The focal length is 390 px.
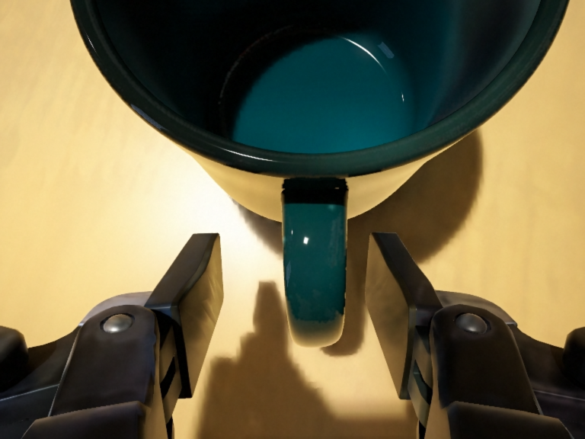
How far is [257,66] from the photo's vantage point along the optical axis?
0.169 meters

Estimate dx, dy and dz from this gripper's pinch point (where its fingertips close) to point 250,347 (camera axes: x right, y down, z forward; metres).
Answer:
(-0.018, 0.038, 0.046)

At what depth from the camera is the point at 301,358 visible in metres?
0.154

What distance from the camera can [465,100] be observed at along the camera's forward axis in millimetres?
86

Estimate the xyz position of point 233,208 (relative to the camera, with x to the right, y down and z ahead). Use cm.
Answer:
(-2.5, -0.5, 16.5)

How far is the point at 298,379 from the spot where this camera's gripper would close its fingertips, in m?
0.066

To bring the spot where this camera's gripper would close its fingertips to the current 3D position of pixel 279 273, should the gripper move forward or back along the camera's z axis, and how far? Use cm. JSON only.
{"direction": "forward", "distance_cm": 5.0}

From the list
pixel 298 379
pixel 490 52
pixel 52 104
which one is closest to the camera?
pixel 490 52

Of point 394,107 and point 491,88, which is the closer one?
point 491,88

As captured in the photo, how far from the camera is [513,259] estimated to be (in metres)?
0.158

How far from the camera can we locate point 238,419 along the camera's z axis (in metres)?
0.151

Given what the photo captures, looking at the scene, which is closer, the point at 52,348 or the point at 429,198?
the point at 52,348

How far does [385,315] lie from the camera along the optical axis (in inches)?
3.50

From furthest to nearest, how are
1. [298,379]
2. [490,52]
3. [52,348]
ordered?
[298,379]
[490,52]
[52,348]

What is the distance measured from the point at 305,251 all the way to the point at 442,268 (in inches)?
3.88

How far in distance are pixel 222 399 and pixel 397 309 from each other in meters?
0.103

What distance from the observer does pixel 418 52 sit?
0.480ft

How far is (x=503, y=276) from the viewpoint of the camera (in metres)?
0.157

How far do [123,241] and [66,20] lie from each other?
0.109m

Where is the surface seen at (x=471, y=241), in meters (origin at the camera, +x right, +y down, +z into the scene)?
(0.073, 0.009, 0.160)

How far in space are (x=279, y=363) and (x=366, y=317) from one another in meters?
0.039

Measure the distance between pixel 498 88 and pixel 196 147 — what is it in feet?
0.186

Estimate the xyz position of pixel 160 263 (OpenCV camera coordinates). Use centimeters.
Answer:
(-5.5, 1.8, 16.2)

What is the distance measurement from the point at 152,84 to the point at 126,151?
3.47 inches

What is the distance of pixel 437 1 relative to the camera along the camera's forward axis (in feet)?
0.404

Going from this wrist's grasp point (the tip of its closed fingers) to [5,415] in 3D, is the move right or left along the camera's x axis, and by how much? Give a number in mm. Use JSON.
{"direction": "left", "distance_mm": 41}

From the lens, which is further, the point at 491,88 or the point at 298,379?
the point at 298,379
